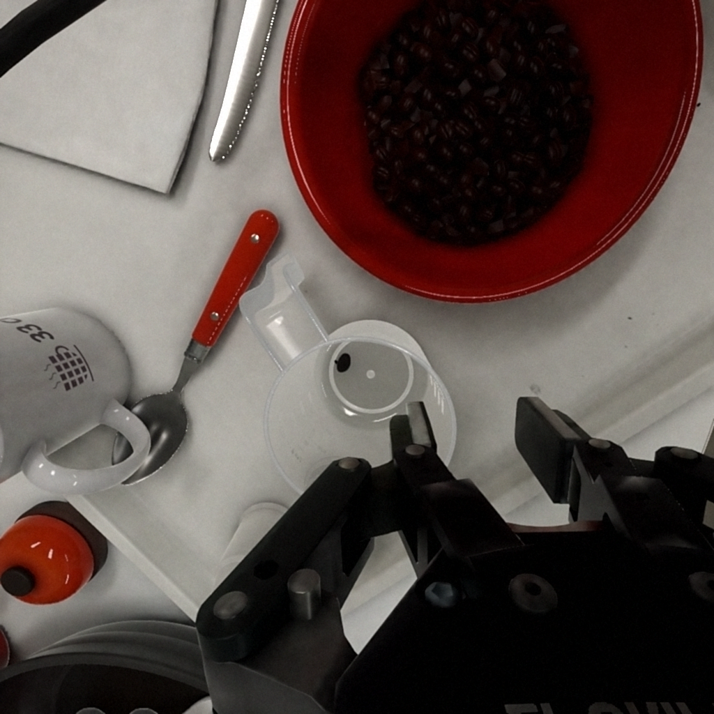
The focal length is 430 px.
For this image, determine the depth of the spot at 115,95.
It's roughly 0.230 metres from the lens.
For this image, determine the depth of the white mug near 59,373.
It's roughly 0.221 metres from the lens.
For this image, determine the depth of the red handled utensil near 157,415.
It's roughly 0.281 metres from the lens.
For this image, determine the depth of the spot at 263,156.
It's roughly 0.236 metres from the lens.
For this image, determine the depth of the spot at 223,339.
It's roughly 0.265 metres from the lens.
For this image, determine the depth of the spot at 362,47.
It's roughly 0.199 metres from the lens.
